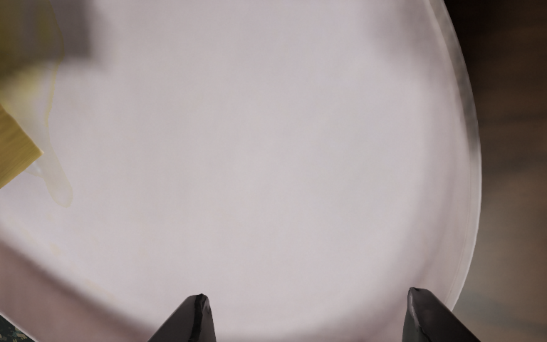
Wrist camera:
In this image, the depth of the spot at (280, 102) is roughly 14.2 centimeters.
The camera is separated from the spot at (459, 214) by 12.3 centimeters.
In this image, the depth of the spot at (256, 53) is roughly 13.8 centimeters.
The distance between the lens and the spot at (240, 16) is 13.5 centimeters.
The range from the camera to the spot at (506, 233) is 17.5 centimeters.
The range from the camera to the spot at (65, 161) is 18.4 centimeters.
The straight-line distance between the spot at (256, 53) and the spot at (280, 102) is 1.2 centimeters.
